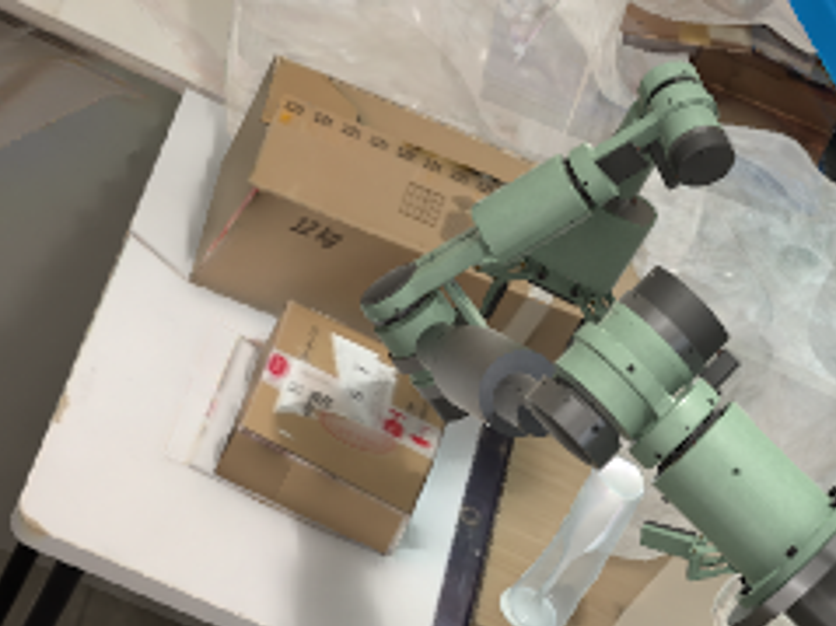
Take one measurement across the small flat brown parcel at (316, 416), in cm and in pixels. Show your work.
True size ≈ 19.1 cm
Endpoints: (249, 385), (429, 470)
Size in the image = √((429 - 249)² + (470 - 385)²) = 199 px
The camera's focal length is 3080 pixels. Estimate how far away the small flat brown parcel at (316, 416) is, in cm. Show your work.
Distance = focal length · true size / size in the image = 3080 · 19.1 / 199 = 295.6 cm
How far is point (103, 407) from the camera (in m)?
2.93
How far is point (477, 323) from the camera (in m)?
2.77
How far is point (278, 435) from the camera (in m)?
2.91
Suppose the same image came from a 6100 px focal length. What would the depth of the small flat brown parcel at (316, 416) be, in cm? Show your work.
Distance = focal length · true size / size in the image = 6100 · 19.1 / 199 = 585.5 cm
